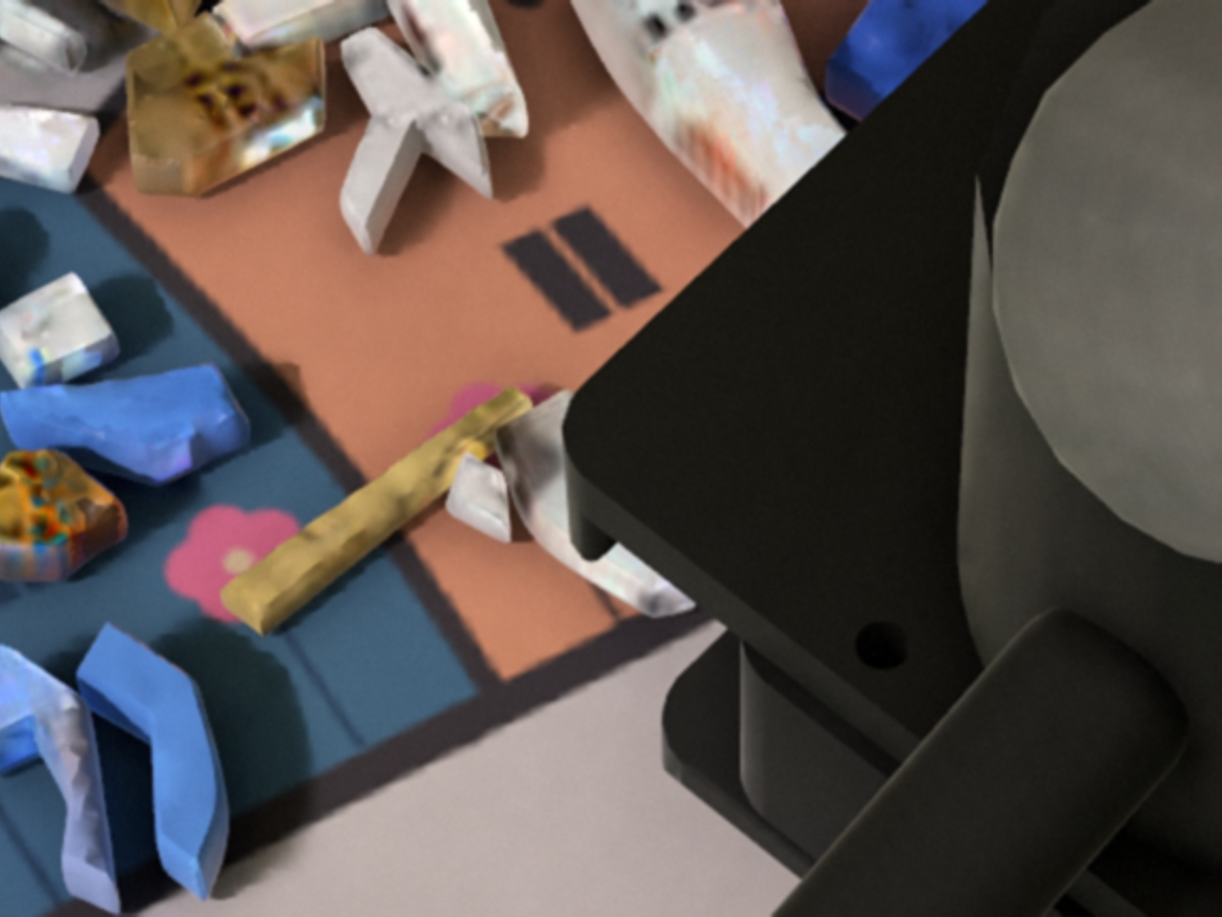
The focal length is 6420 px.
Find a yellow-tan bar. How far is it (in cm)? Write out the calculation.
Pixel: (353, 538)
Edges: (237, 616), (521, 392)
Apparent size = √((521 − 237)² + (616 − 392)²) = 362 px
Physical size ≈ 3.5 cm
Depth = focal length × physical size ÷ apparent size = 6420 × 3.5 ÷ 362 = 62.1 cm
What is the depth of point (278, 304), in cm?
61.2
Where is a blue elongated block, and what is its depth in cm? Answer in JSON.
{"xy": [143, 408], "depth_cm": 59.7}
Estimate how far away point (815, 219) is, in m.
0.48
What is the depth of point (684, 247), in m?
0.61
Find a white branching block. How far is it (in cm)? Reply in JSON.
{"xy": [393, 100], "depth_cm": 61.4}
